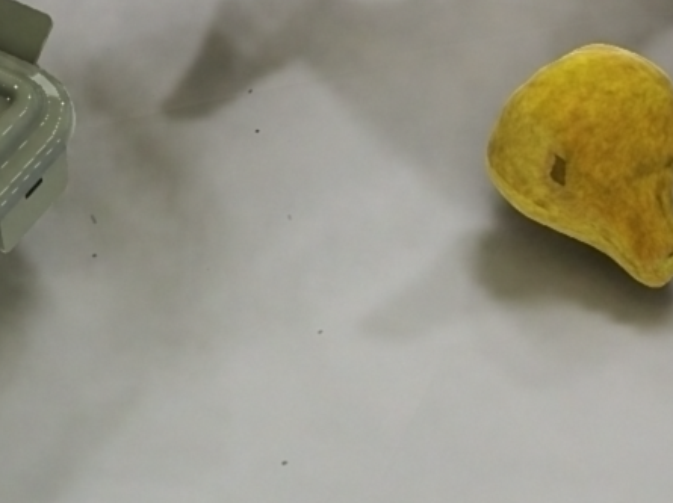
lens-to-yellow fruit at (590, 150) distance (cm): 108.6
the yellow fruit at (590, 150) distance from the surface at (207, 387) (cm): 16.1
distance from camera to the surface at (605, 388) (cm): 108.4
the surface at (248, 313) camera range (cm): 110.8
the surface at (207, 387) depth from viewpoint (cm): 108.5
